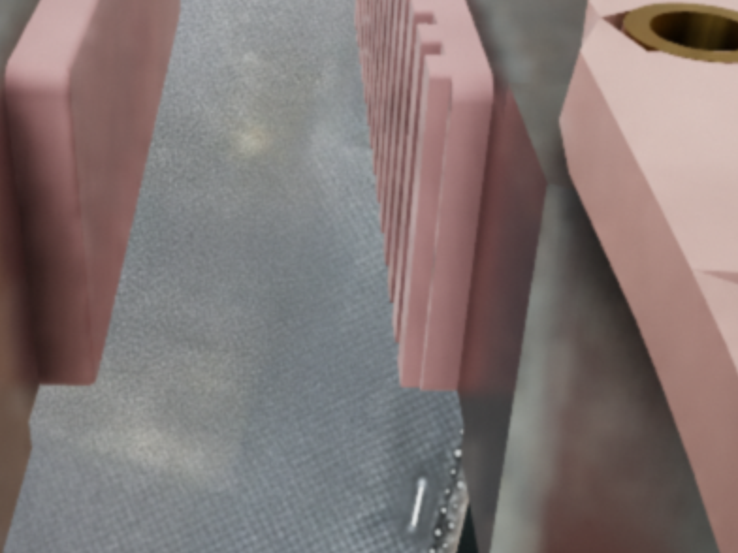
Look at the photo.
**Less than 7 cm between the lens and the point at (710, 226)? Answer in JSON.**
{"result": true}

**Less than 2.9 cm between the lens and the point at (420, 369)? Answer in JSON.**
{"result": false}

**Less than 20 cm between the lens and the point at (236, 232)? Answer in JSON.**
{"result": false}

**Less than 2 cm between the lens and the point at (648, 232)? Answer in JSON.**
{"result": false}

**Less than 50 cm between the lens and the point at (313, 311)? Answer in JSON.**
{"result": true}

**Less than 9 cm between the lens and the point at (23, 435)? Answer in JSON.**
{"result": true}

